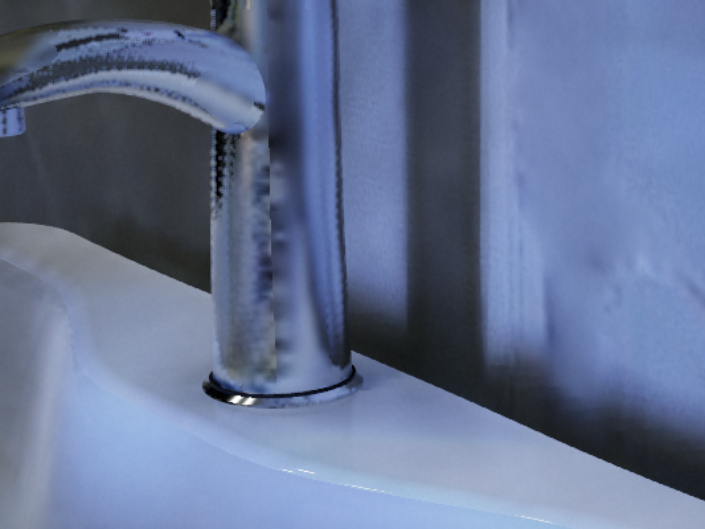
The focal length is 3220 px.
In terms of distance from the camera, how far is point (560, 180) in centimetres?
101.4

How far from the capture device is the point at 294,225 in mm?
999

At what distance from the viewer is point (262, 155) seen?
99.2 cm

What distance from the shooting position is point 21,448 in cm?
115.0

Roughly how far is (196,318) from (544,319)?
0.453 feet

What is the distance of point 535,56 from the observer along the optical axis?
1.01m

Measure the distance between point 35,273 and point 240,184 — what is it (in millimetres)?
199

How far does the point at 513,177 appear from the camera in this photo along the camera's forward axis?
1.03 metres

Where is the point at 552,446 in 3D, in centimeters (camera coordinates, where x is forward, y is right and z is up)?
(97.3, 6.0, -5.5)

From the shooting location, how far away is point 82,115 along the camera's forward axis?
49.88 inches

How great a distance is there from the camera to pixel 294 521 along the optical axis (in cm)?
95.6

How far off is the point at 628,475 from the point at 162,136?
0.33 meters

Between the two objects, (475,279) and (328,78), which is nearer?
(328,78)

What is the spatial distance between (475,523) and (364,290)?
203 mm

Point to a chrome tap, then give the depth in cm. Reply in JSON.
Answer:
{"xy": [277, 323], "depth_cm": 100.6}

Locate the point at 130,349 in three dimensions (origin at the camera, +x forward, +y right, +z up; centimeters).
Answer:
(107.4, -7.4, -2.8)

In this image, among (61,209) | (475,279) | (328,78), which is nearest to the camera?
(328,78)
